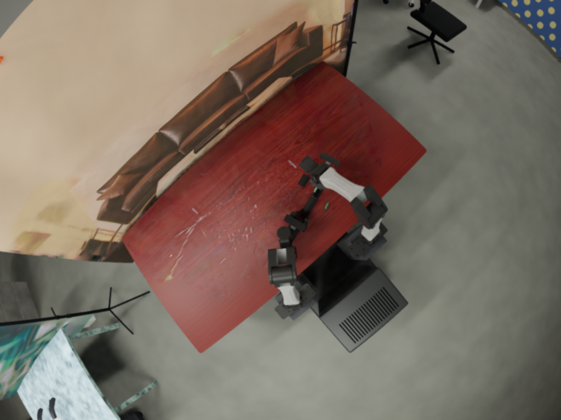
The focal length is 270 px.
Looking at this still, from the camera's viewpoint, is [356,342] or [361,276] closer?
[356,342]

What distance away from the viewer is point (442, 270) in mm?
1785

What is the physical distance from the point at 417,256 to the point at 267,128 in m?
1.46

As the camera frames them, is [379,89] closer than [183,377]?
No

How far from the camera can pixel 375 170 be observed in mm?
1249

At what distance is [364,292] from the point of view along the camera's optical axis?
124.0cm

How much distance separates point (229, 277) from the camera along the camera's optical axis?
1247 mm

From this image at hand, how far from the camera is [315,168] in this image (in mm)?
1015

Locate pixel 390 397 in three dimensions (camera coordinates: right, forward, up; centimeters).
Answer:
(89.4, 164.8, -153.1)

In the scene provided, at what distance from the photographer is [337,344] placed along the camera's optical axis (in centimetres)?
179.7

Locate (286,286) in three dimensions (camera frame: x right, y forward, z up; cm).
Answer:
(2.2, 88.4, -26.2)

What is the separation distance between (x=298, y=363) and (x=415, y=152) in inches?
66.52

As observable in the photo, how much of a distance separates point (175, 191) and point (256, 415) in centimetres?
191.1

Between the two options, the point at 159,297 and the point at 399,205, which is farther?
the point at 399,205

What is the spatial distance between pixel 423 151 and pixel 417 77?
1407 millimetres

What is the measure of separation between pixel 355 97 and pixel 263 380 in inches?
83.04

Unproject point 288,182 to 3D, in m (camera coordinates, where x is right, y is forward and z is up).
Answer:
(0.042, 1.292, 0.135)

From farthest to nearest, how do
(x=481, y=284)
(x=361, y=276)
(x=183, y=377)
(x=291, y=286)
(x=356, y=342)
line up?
(x=183, y=377) → (x=481, y=284) → (x=361, y=276) → (x=356, y=342) → (x=291, y=286)

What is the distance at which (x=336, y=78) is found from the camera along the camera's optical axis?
136.7 cm

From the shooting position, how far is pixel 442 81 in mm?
2054

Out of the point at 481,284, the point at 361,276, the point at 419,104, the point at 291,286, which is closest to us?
the point at 291,286

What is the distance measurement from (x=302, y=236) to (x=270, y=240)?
0.15 metres

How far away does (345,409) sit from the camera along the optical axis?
167.8cm
